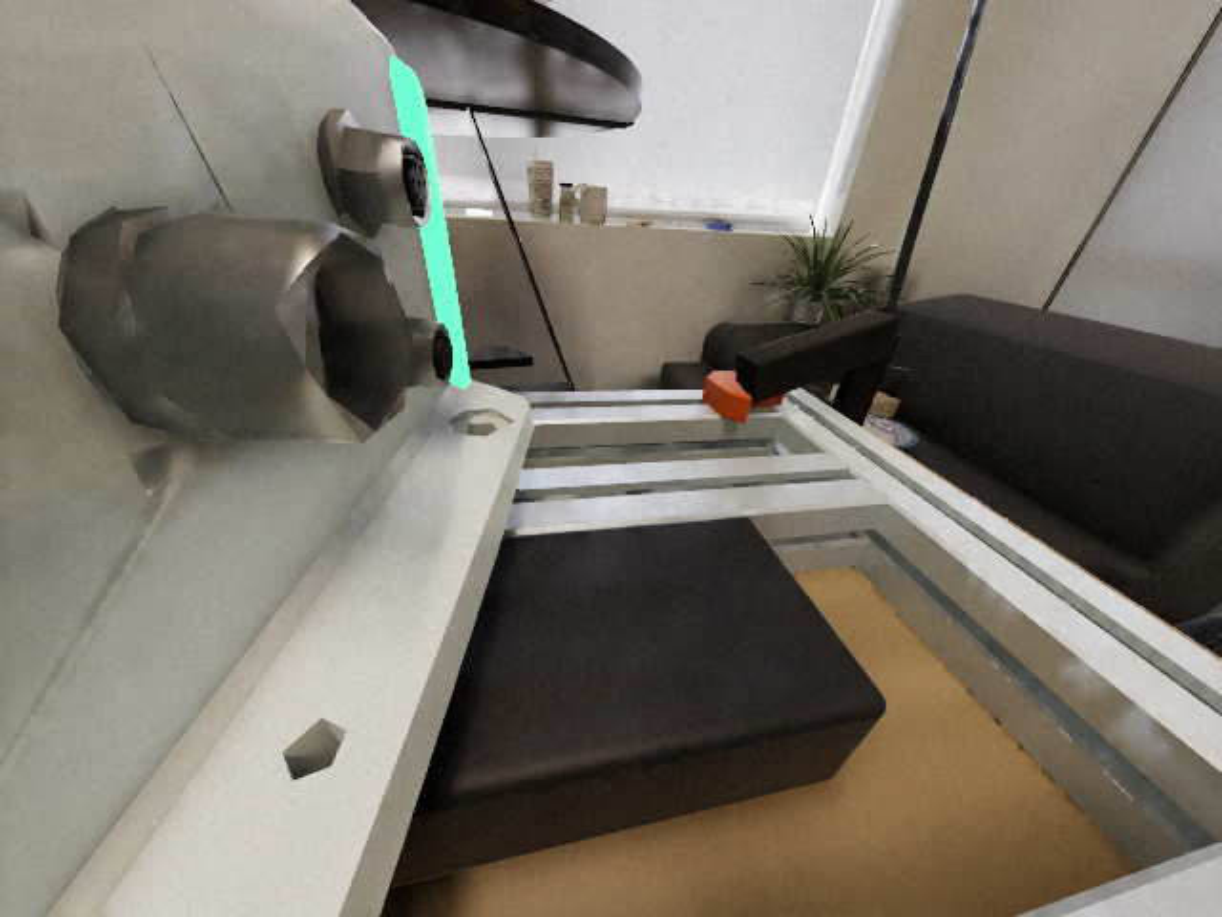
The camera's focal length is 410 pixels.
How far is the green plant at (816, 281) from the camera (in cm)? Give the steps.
True size ~ 31.6 cm
Edge pixels: (814, 223), (818, 322)
Size in pixels = sqrt((818 - 814)**2 + (322 - 223)**2) = 99 px
Depth = focal length * true size / size in pixels = 410 * 31.6 / 99 = 130.9 cm
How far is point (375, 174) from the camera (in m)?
0.064
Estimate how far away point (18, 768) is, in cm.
3.0
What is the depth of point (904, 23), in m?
1.206
